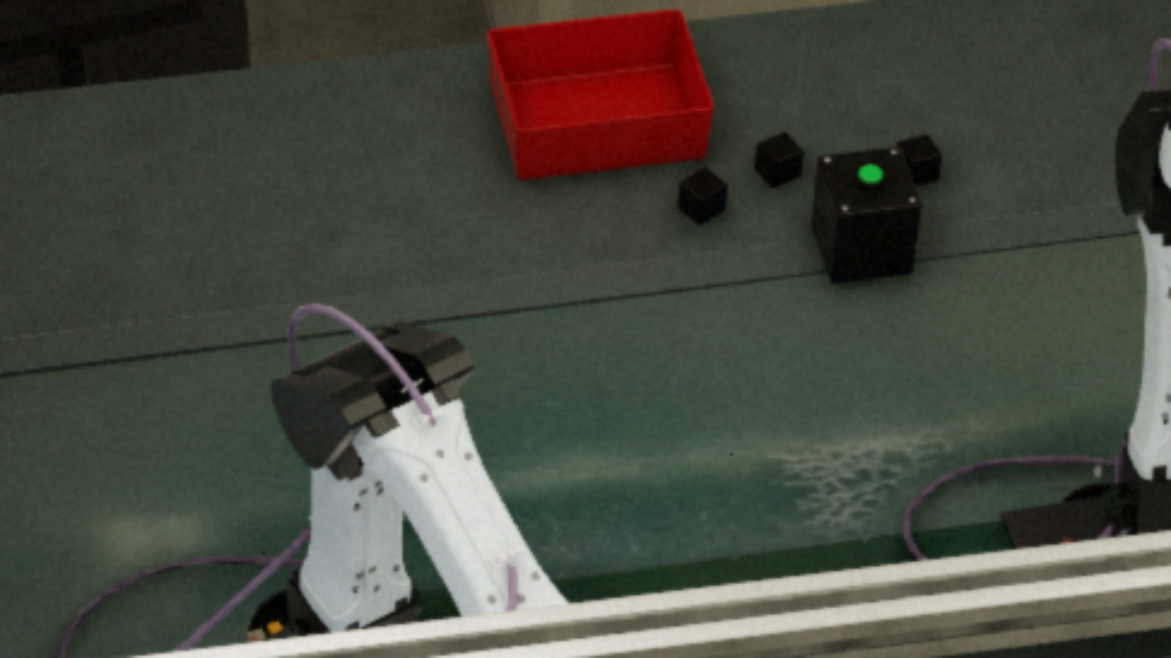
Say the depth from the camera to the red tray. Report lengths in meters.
3.4
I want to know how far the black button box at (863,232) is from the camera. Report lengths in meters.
3.3
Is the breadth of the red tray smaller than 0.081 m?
no
